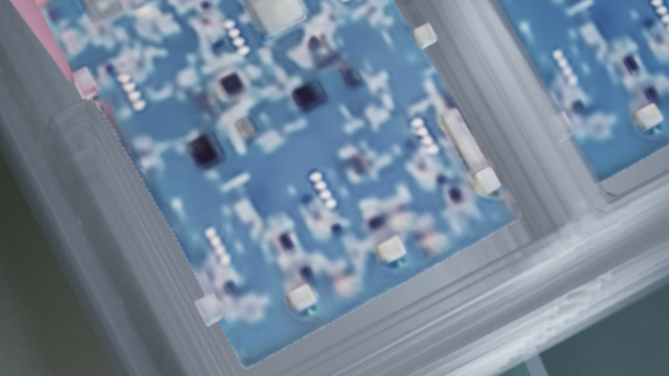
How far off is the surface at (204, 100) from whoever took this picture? Estimated at 78.0 centimeters.
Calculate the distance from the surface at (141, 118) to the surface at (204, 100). It's about 2.2 centimeters.
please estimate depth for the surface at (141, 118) It's about 77.7 centimeters away.
